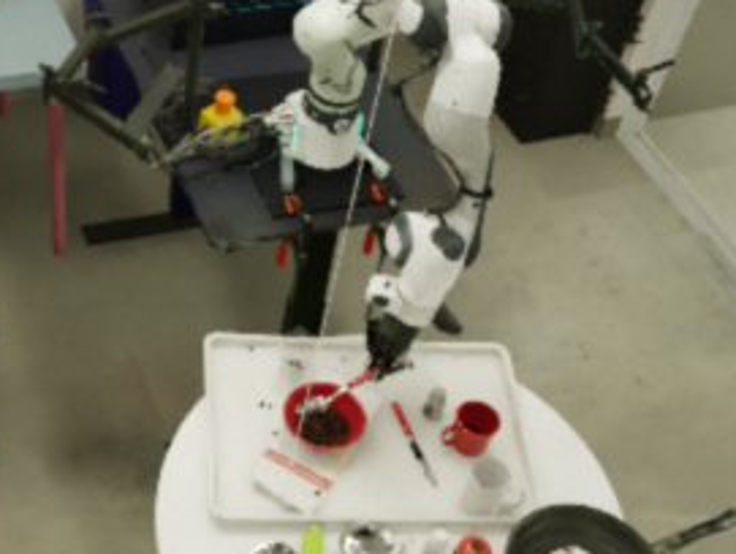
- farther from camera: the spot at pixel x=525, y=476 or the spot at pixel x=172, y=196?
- It would be the spot at pixel x=172, y=196.
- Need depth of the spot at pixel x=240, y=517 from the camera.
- Approximately 2.25 m.
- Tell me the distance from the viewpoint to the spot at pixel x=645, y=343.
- I'd estimate 3.83 m.
